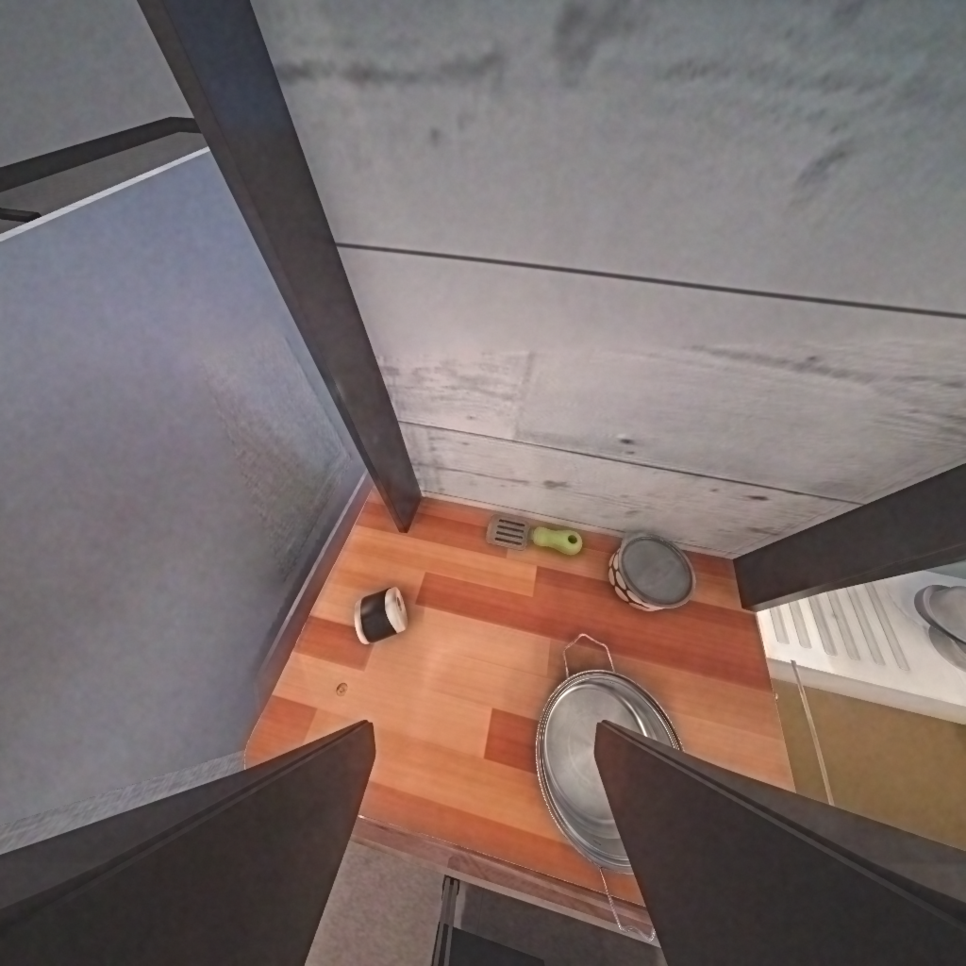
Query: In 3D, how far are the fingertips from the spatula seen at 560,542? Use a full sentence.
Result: The distance separating the spatula seen at 560,542 from the fingertips is 22.0 cm.
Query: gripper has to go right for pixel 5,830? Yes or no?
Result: No
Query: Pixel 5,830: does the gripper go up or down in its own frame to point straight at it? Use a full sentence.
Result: For pointing at pixel 5,830, the required vertical shift in gripper coordinates is down.
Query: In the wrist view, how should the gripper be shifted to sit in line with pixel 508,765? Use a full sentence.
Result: The end effector points straight at pixel 508,765 after shifting 1.8 cm to the right and 16.6 cm down.
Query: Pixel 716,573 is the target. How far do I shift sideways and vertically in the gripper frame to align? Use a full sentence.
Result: In the gripper's frame, pointing the fingers straight at pixel 716,573 calls for a shift of 22.4 cm to the right and 6.7 cm down.
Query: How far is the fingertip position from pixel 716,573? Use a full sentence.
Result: The gap from the gripper tips to pixel 716,573 is around 30.8 cm.
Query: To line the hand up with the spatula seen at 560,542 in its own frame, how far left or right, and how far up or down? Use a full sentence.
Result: Aligning the claw with the spatula seen at 560,542 in the gripper's own frame takes 7.3 cm to the right and 3.8 cm down.
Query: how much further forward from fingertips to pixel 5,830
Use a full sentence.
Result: The remaining forward travel before the fingers are even with pixel 5,830 is 6.4 cm.
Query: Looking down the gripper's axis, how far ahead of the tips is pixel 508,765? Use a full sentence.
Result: The forward distance from the fingertips along the gripper's pointing direction to pixel 508,765 is 10.4 cm.
